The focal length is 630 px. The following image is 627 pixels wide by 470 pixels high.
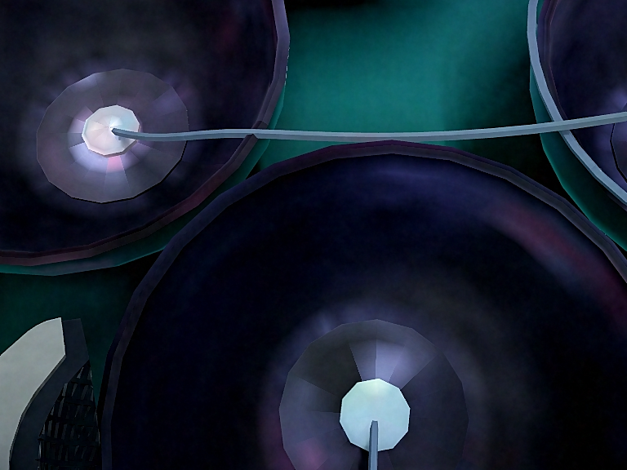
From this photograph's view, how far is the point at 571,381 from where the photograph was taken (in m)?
0.101

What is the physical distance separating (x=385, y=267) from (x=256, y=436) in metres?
0.036

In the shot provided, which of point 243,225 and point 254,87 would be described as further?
point 254,87

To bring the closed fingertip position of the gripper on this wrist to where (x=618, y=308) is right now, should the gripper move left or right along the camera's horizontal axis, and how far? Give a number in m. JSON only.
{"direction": "right", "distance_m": 0.033}

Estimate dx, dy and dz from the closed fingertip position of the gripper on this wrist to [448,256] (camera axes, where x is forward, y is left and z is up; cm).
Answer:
(0.8, -1.2, 1.2)

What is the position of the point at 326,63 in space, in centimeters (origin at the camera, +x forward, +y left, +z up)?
(14.4, -0.3, 3.9)

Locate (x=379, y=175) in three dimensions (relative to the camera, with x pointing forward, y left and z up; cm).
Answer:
(9.7, -1.0, 0.9)

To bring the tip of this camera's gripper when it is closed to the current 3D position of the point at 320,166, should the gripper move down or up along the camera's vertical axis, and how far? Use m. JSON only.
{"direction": "up", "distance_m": 0.026}

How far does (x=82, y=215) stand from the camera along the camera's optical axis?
126 mm

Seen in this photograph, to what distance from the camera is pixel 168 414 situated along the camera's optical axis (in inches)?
3.76

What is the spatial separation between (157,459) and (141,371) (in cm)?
1.3

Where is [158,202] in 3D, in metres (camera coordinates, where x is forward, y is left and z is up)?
(0.126, 0.031, 0.006)

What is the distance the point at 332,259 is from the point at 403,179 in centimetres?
2.0

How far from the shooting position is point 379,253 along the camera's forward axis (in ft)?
0.358

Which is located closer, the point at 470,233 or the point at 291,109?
the point at 470,233

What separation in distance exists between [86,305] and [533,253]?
0.084 metres

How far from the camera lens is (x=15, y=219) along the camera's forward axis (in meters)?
0.121

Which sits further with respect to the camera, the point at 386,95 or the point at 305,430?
the point at 386,95

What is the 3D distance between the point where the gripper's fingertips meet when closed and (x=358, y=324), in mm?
12

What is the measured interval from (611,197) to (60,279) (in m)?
0.101

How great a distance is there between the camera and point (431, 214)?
10.3 centimetres

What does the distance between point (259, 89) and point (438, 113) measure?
4.1 cm

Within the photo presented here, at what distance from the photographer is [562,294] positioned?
0.325 ft

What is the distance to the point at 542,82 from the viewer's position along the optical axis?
0.328 feet

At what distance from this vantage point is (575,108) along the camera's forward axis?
0.127 meters
